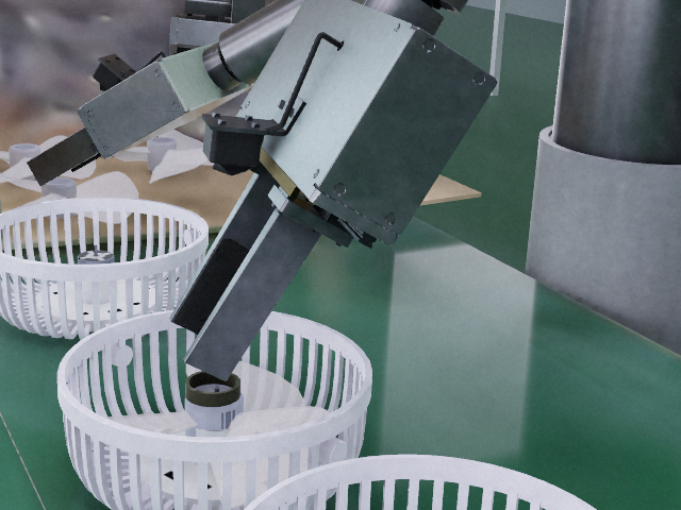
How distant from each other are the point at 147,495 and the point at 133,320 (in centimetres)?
11.1

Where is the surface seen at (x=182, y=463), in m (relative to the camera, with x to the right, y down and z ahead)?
(-0.071, 0.093, 0.478)

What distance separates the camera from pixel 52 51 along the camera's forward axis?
1.146 m

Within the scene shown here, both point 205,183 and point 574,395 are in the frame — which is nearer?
point 574,395

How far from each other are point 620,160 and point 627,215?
0.133 ft

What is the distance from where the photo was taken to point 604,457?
0.596 metres

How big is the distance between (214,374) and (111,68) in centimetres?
43.3

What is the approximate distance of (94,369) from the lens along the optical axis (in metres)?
0.577

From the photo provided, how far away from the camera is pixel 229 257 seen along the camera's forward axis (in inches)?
21.59

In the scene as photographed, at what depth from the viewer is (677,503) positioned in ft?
1.819

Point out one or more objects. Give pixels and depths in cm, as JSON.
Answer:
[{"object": "dark ring", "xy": [206, 400], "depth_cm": 53.9}, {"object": "white fan housing", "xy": [114, 466], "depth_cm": 49.0}]

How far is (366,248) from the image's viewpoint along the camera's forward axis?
0.923 metres

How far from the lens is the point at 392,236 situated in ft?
1.493

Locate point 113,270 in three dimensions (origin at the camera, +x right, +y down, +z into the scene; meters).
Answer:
(-0.145, 0.010, 0.682)

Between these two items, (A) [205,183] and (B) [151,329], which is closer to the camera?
(B) [151,329]

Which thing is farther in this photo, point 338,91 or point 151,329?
point 151,329

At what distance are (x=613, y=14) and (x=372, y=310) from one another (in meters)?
0.275

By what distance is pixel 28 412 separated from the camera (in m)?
0.616
